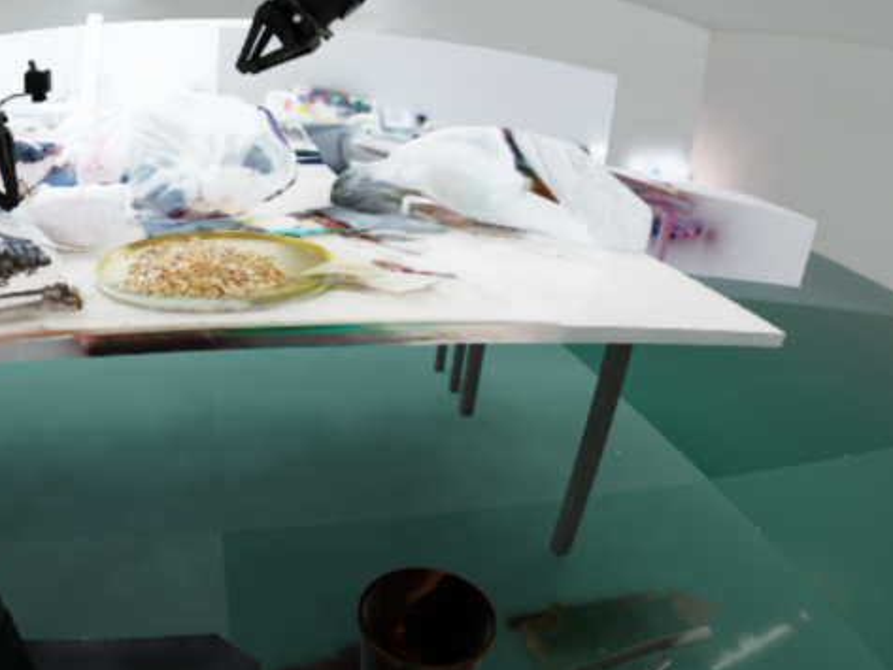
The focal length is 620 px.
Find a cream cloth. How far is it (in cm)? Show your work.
Pixel: (350, 267)
Edges: (321, 266), (428, 287)
Span in pixels = √((428 − 321)² + (287 − 266)²) = 109 px
Real span ≈ 14.5 cm
Distance = focal length × real span / span in pixels = 620 × 14.5 / 109 = 82.5 cm
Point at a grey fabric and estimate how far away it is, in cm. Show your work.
Pixel: (431, 229)
Edges: (319, 216), (449, 231)
Span in pixels = √((449 − 319)² + (231 − 216)²) = 131 px
Real span ≈ 24.9 cm
Distance = focal length × real span / span in pixels = 620 × 24.9 / 131 = 117.8 cm
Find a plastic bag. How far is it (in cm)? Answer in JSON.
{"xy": [450, 174], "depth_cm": 110.7}
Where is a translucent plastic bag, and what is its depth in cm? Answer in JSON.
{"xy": [176, 167], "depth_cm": 102.3}
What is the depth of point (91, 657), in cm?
81.9
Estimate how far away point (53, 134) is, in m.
1.338
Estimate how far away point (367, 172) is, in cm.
122.6
